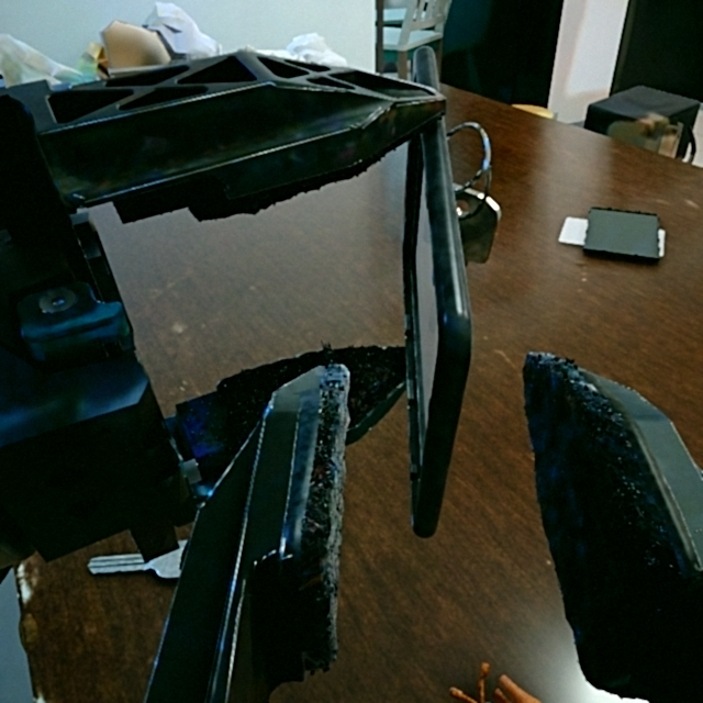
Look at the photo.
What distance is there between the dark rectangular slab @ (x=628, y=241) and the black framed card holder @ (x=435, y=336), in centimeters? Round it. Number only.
49
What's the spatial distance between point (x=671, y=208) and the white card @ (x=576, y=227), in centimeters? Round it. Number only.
12
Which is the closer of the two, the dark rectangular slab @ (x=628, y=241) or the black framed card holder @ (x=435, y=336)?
black framed card holder
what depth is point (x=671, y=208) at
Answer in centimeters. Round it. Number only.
62
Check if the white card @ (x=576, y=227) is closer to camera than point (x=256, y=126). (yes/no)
no
